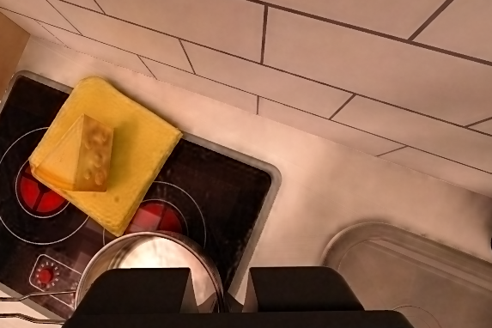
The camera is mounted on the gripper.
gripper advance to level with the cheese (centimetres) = 4.5
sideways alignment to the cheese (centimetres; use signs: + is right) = -10.6
